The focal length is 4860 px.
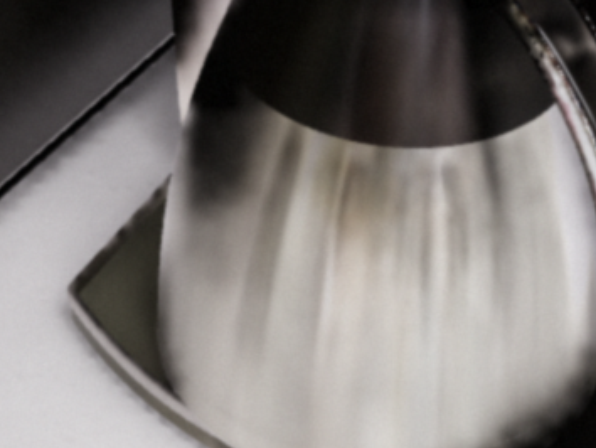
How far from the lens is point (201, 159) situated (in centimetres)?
158.8

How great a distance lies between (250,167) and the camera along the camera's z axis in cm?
156.5

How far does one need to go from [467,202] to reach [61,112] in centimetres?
22.5

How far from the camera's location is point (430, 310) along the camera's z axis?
1566 mm

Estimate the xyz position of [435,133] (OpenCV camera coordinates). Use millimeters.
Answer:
(43, -29, 1541)

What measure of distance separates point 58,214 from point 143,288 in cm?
6.4

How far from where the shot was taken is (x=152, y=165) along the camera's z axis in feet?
5.785

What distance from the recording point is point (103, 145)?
177.1 centimetres

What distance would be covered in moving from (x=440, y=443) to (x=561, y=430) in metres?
0.053

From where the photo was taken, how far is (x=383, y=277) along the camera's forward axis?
5.115ft

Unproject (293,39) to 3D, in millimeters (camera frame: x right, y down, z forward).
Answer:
(-1, -59, 1544)

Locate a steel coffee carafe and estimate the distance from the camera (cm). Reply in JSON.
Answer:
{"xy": [372, 278], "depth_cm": 156.0}

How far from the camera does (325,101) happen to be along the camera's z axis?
154.2 cm

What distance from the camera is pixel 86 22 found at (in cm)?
171.7

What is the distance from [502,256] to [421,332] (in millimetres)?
36
